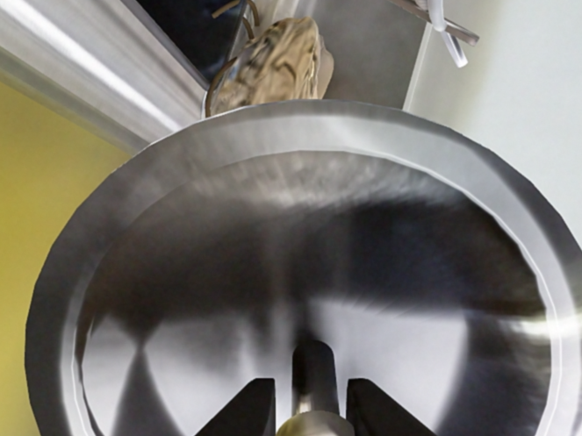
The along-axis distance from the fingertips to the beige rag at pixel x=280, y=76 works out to thirty-two centimetres.
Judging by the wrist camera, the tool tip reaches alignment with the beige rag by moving up.
